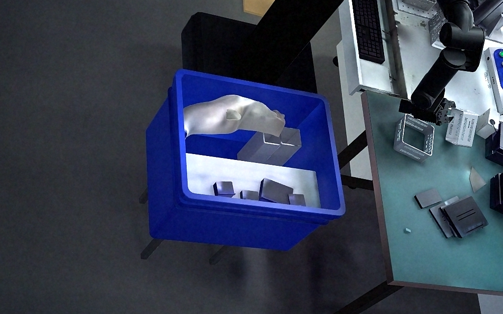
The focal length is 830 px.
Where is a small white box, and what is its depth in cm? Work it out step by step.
Location: (483, 128)
Endpoints: (475, 133), (500, 113)
Size in the image = √((500 − 475)² + (133 − 113)²) = 32 px
Physical size ≈ 12.2 cm
Depth = focal length × physical size ÷ size in the image = 830 × 12.2 ÷ 32 = 316.4 cm
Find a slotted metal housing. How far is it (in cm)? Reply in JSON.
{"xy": [458, 143], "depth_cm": 304.1}
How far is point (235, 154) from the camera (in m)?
3.286
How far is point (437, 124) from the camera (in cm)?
297.7
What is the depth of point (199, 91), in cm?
298.6
